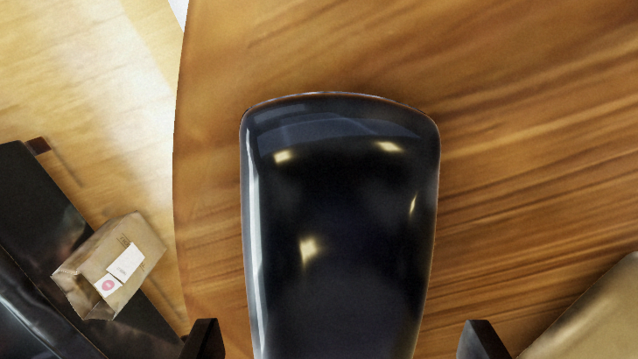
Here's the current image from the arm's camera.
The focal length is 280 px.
> Out of the black glasses case at (346, 178) and the paper bag at (101, 288), which is closer in?
black glasses case
> So how far is the point at (283, 66) from the paper bag at (101, 288)? [cm] No need to be exact. Digits only.
117
> Could you estimate how far the point at (569, 256) is from the camera? [cm] No need to be exact. Digits only.
12
